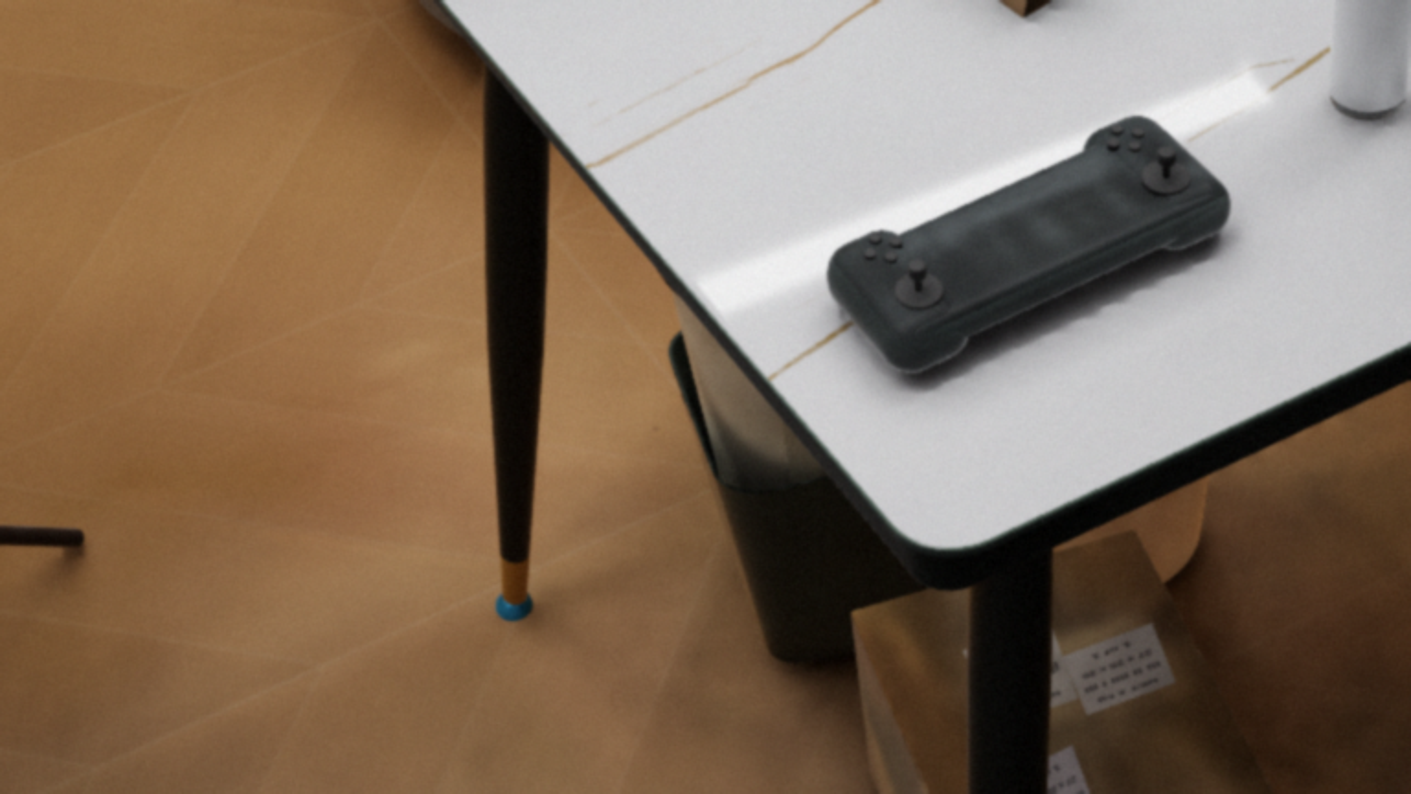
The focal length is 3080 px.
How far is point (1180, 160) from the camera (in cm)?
164.1
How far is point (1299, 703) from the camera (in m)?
2.39
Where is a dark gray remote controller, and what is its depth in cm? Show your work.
Pixel: (925, 304)
Edges: (852, 321), (1197, 160)
Span in pixels = √((1197 − 852)² + (321 − 160)²) = 381 px
True span ≈ 20.9 cm
Depth = focal length × true span / span in pixels = 3080 × 20.9 / 381 = 169.0 cm
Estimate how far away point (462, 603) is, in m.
2.55
